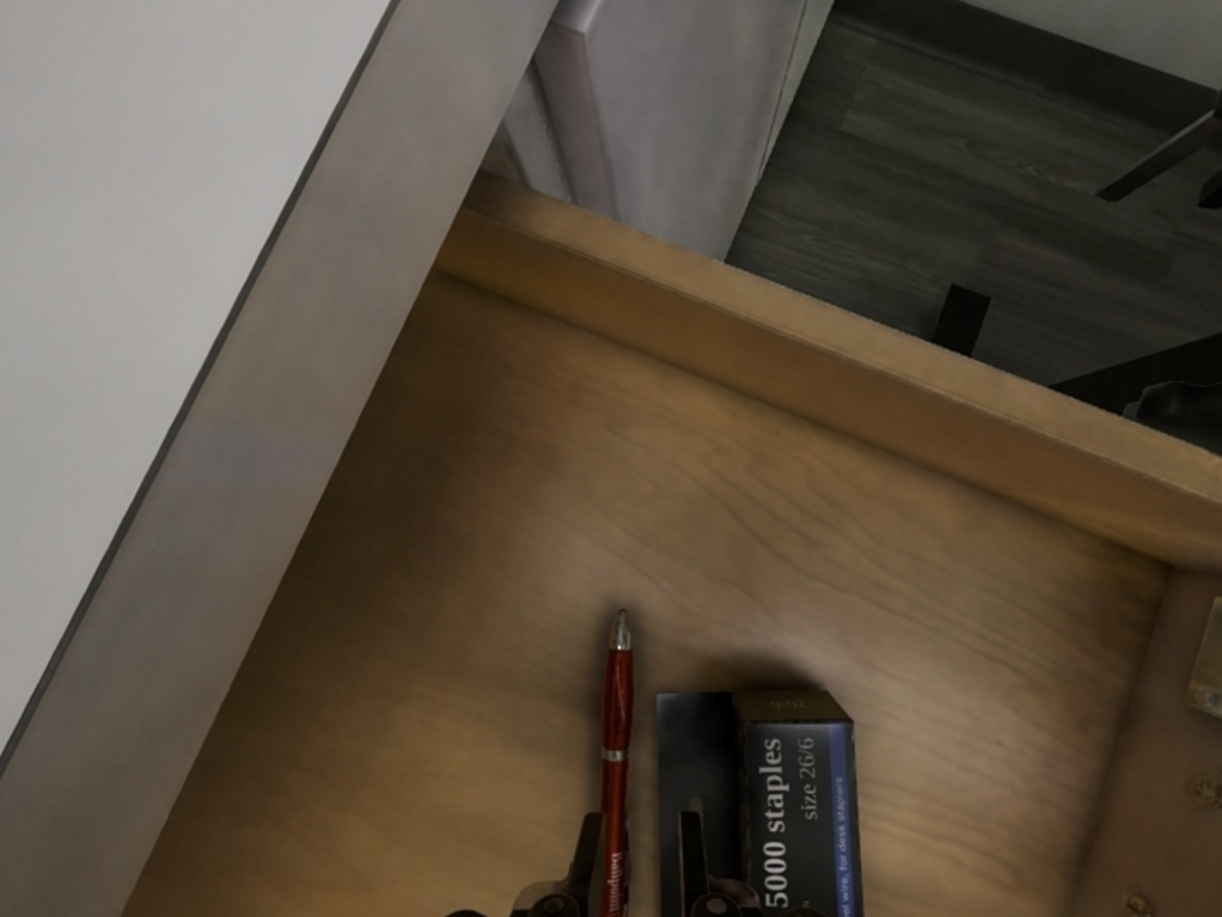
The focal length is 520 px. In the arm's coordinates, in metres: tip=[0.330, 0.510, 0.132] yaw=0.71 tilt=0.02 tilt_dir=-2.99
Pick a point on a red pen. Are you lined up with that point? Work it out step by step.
Red pen: pixel (616, 844)
Going straight down, the gripper lands at: (648, 765)
Gap right in the picture ~ -0.012 m
Gap up in the picture ~ -0.023 m
Picture right, in the arm's axes = (cos(yaw), sin(yaw)) = (cos(0.71), sin(0.71)) = (0.758, 0.652)
Picture up, in the arm's axes = (-sin(yaw), cos(yaw)) = (-0.652, 0.758)
Move = gap right * picture right + gap up * picture up = -0.012 * (0.758, 0.652) + (-0.023) * (-0.652, 0.758) = (0.006, -0.025) m
New position = tip + move = (0.330, 0.510) + (0.006, -0.025) = (0.336, 0.485) m
Length of the move = sqrt(0.006**2 + (-0.025)**2) = 0.026 m
Lined up (within 0.02 m)? 0.026 >= 0.02, so no
